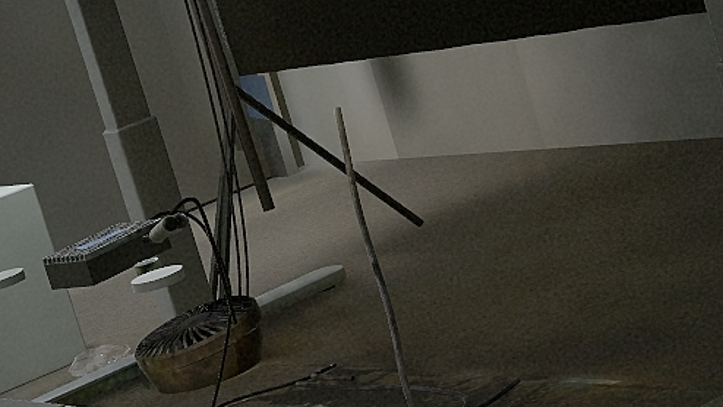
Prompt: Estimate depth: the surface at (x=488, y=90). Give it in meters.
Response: 4.82 m.

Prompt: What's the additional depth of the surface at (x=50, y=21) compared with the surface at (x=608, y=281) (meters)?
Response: Approximately 1.61 m.

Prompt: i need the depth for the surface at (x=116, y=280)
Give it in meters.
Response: 4.72 m.

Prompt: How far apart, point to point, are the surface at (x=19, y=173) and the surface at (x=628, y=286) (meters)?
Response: It comes to 1.98 m.

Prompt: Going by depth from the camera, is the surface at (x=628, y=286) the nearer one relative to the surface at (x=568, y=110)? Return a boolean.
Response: True

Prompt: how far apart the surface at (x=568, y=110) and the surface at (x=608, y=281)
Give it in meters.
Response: Somewhere around 1.19 m.

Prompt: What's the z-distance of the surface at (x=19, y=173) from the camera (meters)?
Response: About 5.05 m.

